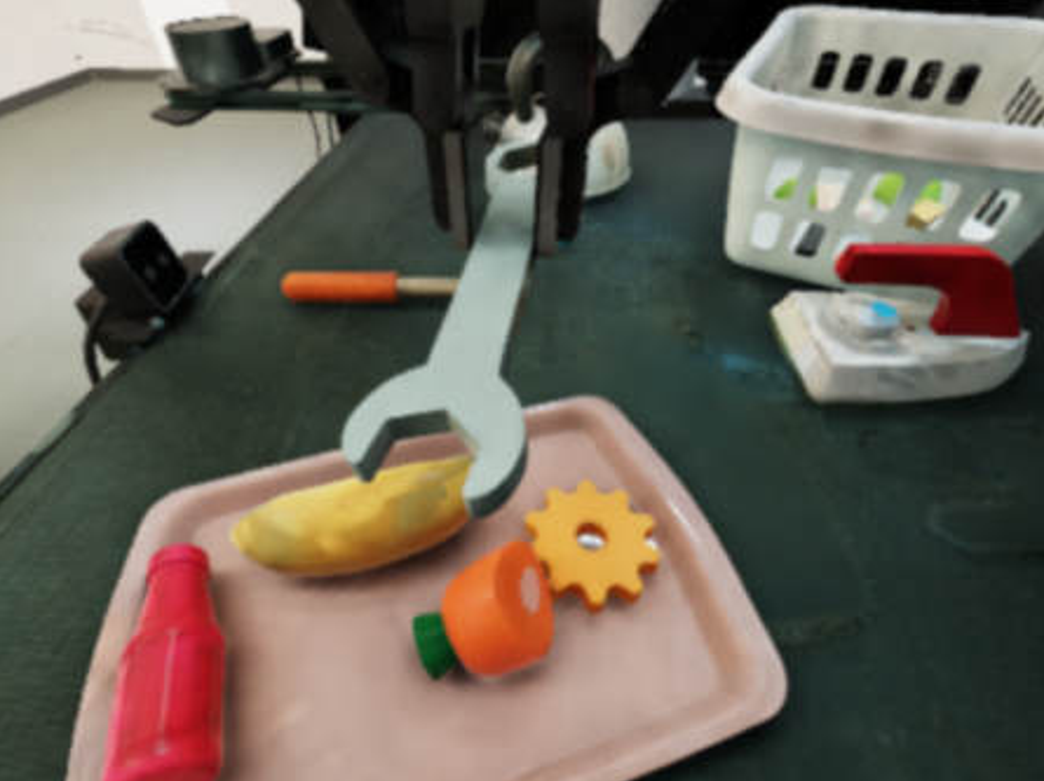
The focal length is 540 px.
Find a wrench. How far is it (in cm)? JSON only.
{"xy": [479, 320], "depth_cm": 14.9}
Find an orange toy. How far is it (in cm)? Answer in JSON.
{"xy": [507, 632], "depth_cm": 16.4}
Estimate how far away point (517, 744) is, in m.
0.169
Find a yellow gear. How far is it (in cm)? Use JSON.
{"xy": [613, 514], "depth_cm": 22.0}
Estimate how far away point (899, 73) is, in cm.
72.2
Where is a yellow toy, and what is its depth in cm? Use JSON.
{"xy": [270, 540], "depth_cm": 19.3}
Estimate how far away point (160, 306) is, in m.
0.327
